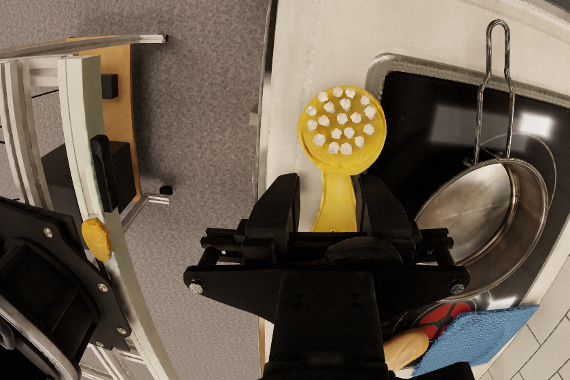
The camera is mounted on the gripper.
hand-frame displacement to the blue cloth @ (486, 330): 15 centimeters right, then 17 centimeters down, then 1 centimeter forward
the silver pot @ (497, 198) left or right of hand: right
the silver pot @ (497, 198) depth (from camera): 18 centimeters
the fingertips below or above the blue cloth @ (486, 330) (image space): above
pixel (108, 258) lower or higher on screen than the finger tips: lower
